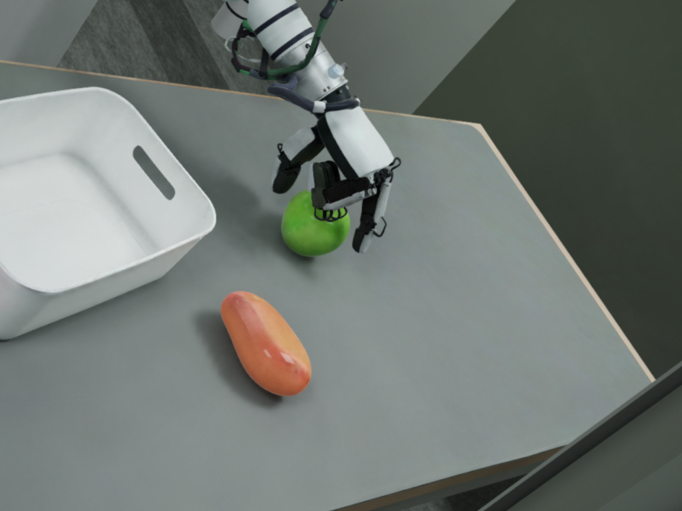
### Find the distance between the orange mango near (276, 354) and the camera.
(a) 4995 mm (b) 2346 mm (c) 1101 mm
c

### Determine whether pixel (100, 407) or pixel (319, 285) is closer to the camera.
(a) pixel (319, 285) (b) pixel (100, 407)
b

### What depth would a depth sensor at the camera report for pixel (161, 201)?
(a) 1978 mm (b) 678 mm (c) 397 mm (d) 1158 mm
d

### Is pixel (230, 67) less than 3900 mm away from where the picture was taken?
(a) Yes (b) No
a

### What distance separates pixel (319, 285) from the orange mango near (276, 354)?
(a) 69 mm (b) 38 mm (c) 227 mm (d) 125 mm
c

